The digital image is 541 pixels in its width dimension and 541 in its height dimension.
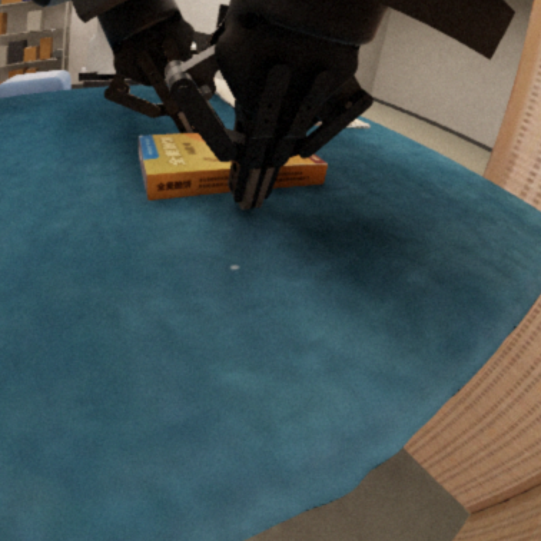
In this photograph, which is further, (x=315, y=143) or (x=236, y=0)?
(x=315, y=143)

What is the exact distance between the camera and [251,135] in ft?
0.513

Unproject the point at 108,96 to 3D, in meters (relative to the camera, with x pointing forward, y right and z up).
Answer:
(0.236, -0.156, 0.149)

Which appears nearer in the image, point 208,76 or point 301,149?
point 208,76

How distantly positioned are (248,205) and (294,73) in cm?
9.4

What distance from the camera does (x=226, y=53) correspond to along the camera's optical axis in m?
0.115

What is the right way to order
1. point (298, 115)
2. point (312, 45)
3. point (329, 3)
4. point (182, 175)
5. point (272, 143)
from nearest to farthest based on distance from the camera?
point (329, 3) < point (312, 45) < point (298, 115) < point (272, 143) < point (182, 175)

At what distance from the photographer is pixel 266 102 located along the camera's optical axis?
0.139 m

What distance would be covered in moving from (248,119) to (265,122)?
0.012m

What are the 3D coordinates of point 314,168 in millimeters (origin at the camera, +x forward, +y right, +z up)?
(255, 36, 85)

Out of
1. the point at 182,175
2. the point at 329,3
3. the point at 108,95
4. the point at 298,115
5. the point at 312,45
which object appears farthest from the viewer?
the point at 108,95

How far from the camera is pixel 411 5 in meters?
0.058

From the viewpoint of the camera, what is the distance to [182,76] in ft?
0.387

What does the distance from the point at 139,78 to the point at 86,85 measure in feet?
1.687

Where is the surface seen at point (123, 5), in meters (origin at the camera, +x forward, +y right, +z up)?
(0.178, -0.133, 0.207)

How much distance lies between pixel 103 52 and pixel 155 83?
52.4 cm

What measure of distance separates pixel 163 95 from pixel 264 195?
15.4cm

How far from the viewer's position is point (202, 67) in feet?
0.402

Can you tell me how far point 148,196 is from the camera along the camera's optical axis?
8.22 inches

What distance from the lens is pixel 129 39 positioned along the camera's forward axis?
0.212 metres

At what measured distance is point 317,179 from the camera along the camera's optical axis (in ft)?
0.869

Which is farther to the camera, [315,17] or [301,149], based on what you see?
[301,149]

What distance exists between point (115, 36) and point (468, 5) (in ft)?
0.886
